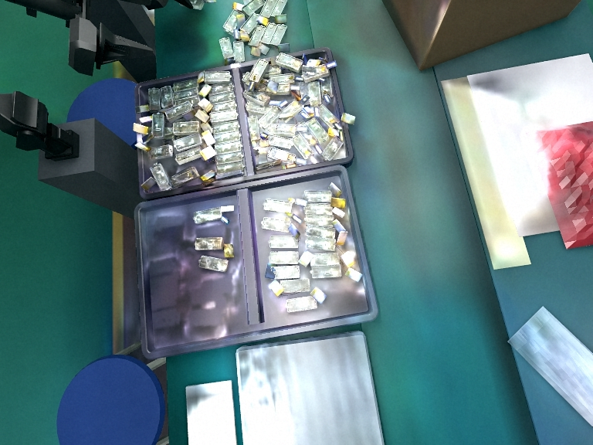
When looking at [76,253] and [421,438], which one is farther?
[76,253]

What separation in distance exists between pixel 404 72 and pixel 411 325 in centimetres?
57.0

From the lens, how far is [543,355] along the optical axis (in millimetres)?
590

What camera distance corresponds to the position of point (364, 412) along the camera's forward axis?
1.893 ft

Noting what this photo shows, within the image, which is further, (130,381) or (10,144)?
(10,144)

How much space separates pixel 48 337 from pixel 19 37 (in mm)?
1567

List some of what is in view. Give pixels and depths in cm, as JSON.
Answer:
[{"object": "translucent case", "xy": [215, 245], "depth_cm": 67.1}, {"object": "white paper sheet", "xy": [571, 101], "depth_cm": 70.5}, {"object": "small plastic case", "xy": [323, 73], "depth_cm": 72.9}, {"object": "dark compartment tray", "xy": [172, 167], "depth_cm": 73.2}]

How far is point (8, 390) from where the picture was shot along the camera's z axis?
1.305 metres

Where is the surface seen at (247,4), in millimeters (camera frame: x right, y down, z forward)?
(-123, -547, 808)

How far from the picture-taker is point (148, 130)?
2.399 ft

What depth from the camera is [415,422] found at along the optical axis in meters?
0.595

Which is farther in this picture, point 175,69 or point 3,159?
point 3,159

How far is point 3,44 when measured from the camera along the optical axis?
5.595 ft

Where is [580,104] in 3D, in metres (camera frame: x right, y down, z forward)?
(0.618, -0.256, 0.702)

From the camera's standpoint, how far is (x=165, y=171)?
73.1 cm

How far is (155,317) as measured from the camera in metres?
0.659

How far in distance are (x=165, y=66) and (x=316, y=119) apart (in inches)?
16.27

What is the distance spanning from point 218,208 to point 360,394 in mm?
456
